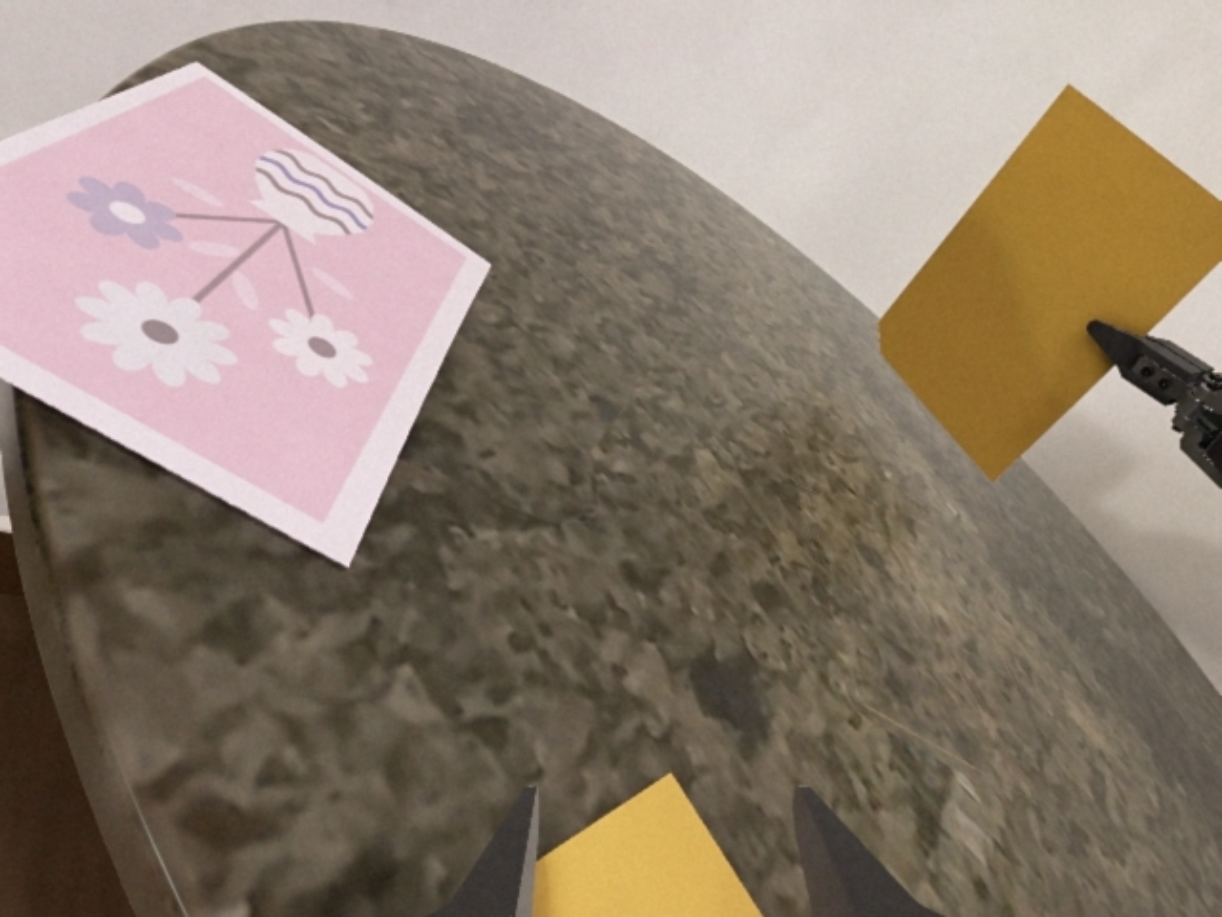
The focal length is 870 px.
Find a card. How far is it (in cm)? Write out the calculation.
Position in the image: (1005, 289)
Edge pixels: (941, 425), (1159, 153)
Span in the image = √((1159 - 941)² + (425 - 153)²) = 349 px
True span ≈ 18.7 cm
Distance from the camera = focal length × true span / span in the image = 870 × 18.7 / 349 = 46.6 cm
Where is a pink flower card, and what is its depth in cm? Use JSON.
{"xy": [260, 310], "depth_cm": 24.6}
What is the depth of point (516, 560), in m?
0.25
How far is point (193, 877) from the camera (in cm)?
14.3
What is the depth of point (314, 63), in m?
0.39
